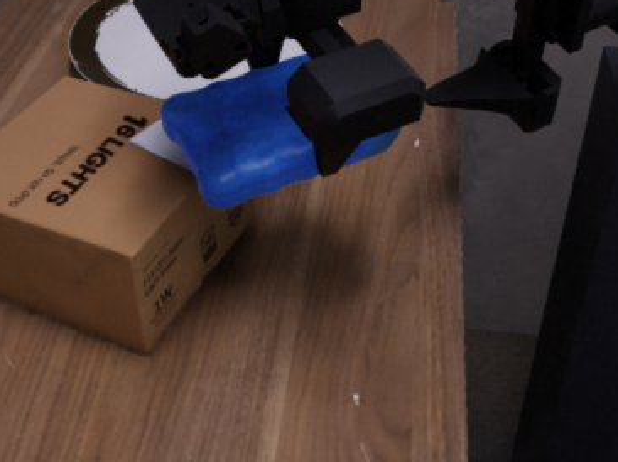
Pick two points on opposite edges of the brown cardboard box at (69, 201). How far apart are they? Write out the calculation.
Real size ≈ 17.8 cm
Edge pixels: (1, 128), (177, 316)
Size in the image = √((177 − 1)² + (316 − 128)²) = 258 px
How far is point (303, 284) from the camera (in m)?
0.669
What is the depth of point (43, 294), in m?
0.625
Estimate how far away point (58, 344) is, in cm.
62.2
